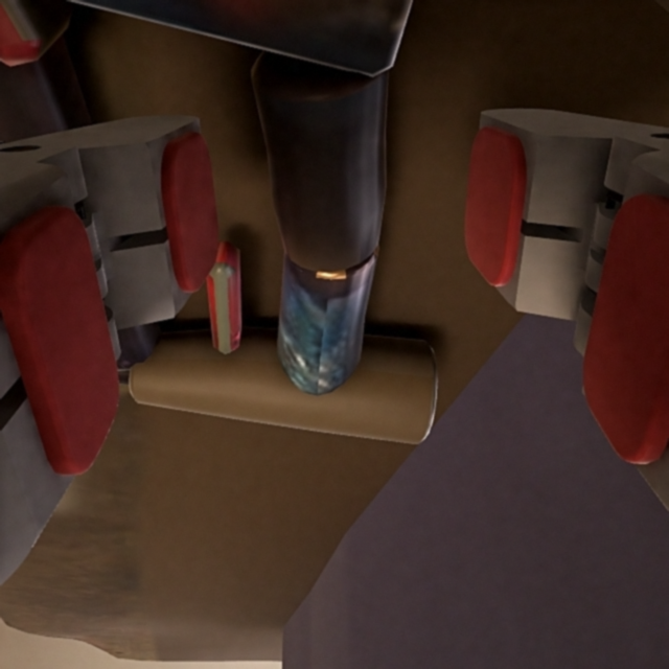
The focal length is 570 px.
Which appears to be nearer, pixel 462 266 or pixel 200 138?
pixel 200 138

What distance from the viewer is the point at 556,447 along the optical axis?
0.740 ft

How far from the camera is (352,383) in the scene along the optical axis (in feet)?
0.779

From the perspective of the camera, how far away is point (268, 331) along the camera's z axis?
25.1 centimetres

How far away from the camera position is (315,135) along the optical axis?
0.146 metres

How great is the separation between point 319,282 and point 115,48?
0.303ft

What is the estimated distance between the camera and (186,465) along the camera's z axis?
0.378 m

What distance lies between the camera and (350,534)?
0.470 meters

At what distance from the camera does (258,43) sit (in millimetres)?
133

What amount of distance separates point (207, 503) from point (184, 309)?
0.223 meters

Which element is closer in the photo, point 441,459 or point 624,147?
point 624,147

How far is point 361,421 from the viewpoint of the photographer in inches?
9.51

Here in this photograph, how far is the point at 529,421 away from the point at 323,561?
1.186ft

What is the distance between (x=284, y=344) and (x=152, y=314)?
11.4 cm

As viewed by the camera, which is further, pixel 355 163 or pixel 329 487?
pixel 329 487

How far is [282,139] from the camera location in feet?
0.495

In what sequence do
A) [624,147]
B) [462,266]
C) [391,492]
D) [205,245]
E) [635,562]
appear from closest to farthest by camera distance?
[624,147] → [205,245] → [635,562] → [462,266] → [391,492]

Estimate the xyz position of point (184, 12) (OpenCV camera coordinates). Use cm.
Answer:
(-3.4, -7.2, 12.7)

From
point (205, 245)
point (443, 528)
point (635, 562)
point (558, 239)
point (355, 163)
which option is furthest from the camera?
point (443, 528)

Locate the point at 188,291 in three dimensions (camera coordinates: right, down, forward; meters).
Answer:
(-0.031, -0.009, 0.120)

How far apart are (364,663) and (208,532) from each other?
0.538 ft

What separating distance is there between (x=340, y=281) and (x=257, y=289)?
66 millimetres

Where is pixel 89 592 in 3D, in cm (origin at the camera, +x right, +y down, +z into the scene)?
(-26.0, 27.3, 60.3)
